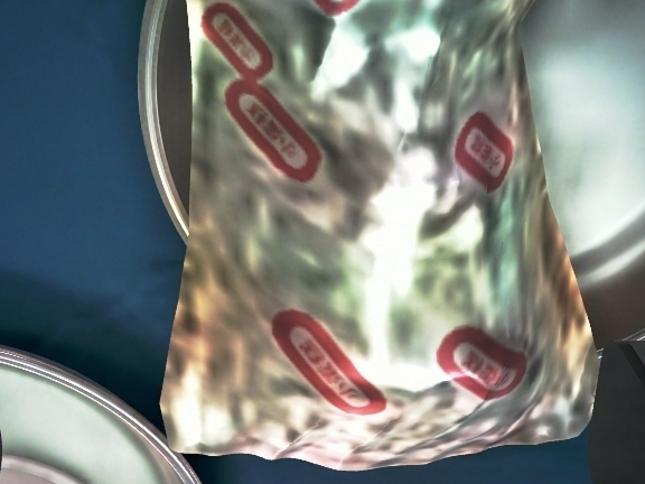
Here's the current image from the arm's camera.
Q1. From where this photo was taken, how far away is pixel (296, 456)? (in cm) Just the number.
A1. 20.4

Q2. Please tell me whether pixel (121, 146) or pixel (290, 56) is farther from the camera.
A2. pixel (121, 146)

Q3. Distance from camera to pixel (19, 36): does it exceed 30 centimetres? Yes or no?
A3. No.

Q4. Calculate the distance from pixel (296, 456) to pixel (121, 146). (in cm) Just the number.
A4. 7.8

Q5. What is the distance between pixel (221, 128) and pixel (57, 124), measured point to point? (in cm) Just the number.
A5. 4.9

Q6. I'd like to know the distance between pixel (290, 56) and pixel (531, 312). (in cm) Just the number.
A6. 6.9

